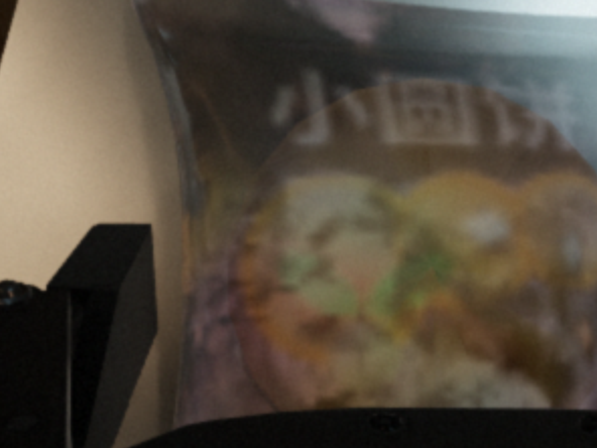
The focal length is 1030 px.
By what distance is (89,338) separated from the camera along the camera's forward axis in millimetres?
108

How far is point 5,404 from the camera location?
0.276ft

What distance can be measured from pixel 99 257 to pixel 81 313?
1.3cm

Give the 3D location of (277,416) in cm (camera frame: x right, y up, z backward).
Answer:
(-0.2, -1.4, -7.5)

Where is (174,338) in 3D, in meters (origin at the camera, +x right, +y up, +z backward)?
(-0.018, -0.017, -0.154)

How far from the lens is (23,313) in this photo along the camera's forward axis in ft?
0.327

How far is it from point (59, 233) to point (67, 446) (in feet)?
0.269

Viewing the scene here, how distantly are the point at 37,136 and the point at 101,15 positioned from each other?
0.021 metres

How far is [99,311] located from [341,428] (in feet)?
0.146

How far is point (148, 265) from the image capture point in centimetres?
12.8

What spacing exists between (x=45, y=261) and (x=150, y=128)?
2.5 cm

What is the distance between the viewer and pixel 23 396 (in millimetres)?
85

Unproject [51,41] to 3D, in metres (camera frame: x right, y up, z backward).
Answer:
(-0.038, 0.028, -0.162)

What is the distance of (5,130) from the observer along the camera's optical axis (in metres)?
0.160

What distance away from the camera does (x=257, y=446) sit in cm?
7.1

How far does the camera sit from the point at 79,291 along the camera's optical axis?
0.371 ft

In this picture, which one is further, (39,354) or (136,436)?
(136,436)

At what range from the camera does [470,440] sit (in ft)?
0.235

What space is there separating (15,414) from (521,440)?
39mm
